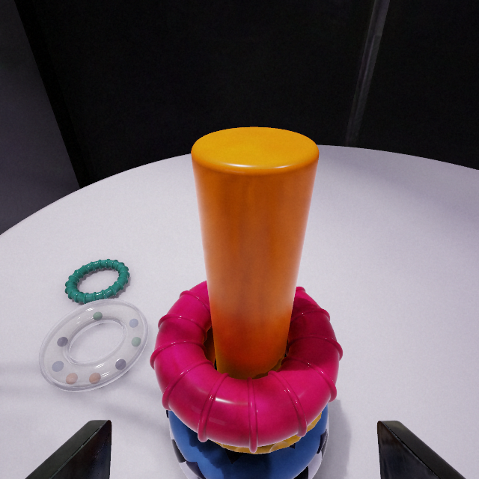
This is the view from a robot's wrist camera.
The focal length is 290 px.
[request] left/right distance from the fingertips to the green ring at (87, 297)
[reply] left by 15.0 centimeters
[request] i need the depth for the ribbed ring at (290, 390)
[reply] 11.6 centimeters
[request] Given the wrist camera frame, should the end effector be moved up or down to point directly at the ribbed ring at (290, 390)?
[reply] up
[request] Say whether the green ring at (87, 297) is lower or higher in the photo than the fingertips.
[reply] higher
